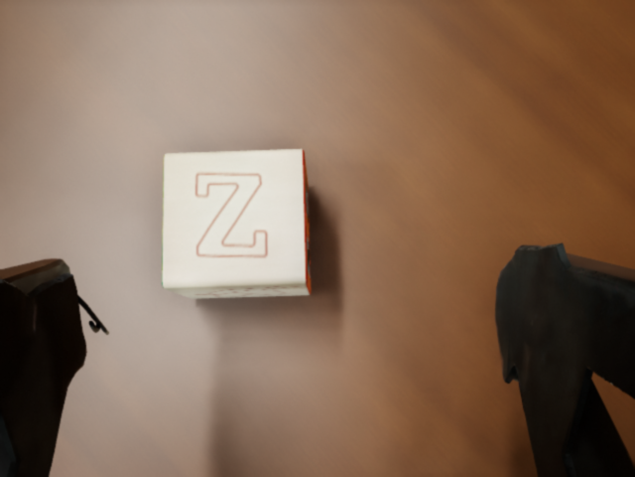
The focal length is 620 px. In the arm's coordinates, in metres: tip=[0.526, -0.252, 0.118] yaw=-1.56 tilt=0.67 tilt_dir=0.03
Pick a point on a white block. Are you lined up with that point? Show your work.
White block: pixel (233, 227)
Spot straight below the gripper: (305, 309)
Gap right in the image ~ -0.014 m
Gap up in the image ~ 0.016 m
Image right, in the arm's axes = (cos(yaw), sin(yaw)) = (cos(-1.56), sin(-1.56)) = (0.011, -1.000)
Image up, in the arm's axes = (-sin(yaw), cos(yaw)) = (1.000, 0.011)
Move = gap right * image right + gap up * image up = -0.014 * (0.011, -1.000) + 0.016 * (1.000, 0.011) = (0.016, 0.014) m
Goal = tip + move = (0.526, -0.252) + (0.016, 0.014) = (0.542, -0.238) m
Length of the move = sqrt(0.016**2 + 0.014**2) = 0.021 m
Lined up (within 0.02 m)? 0.021 >= 0.02, so no
